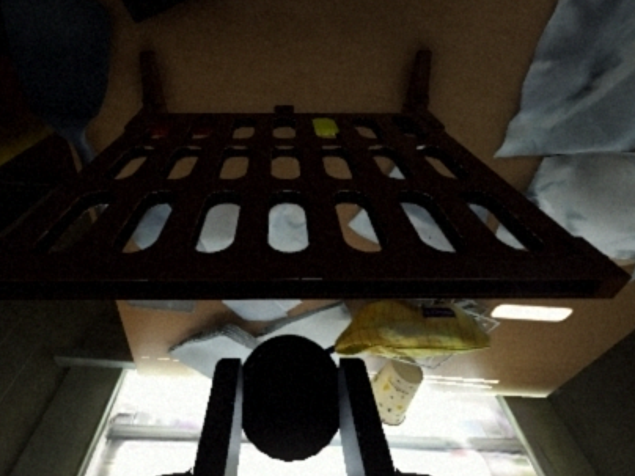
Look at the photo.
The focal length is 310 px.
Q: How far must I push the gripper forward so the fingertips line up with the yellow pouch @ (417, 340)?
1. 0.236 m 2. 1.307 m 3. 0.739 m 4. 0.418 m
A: 1. 0.236 m
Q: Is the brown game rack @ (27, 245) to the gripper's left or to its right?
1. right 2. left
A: 2. left
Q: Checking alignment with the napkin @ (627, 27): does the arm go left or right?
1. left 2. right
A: 2. right
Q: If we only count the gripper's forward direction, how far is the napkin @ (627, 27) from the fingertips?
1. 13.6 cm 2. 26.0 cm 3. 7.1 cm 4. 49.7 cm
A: 2. 26.0 cm
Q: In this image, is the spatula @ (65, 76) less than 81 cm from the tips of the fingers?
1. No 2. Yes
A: 2. Yes
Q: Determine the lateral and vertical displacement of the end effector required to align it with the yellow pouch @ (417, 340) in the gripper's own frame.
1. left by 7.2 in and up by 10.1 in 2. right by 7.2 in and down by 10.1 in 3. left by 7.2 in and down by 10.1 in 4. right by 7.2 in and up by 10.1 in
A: 2. right by 7.2 in and down by 10.1 in
